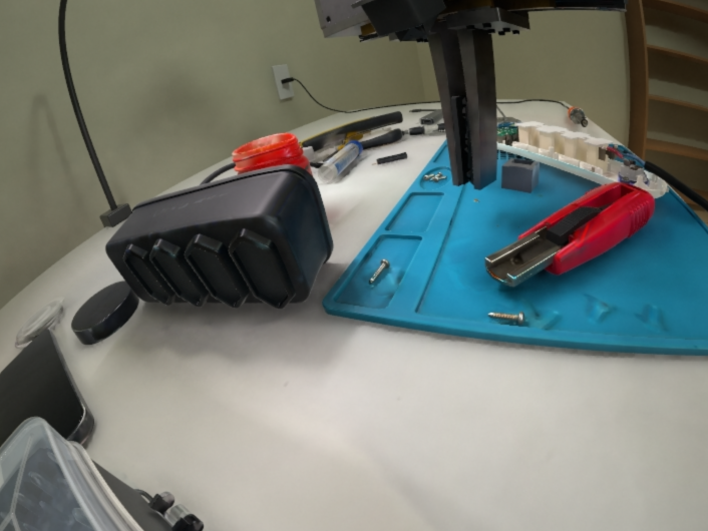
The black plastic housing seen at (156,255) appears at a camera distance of 13.7 centimeters.
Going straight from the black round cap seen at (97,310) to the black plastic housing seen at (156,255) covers 8.5 centimeters.
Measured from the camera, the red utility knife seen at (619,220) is 11.5 centimeters away.
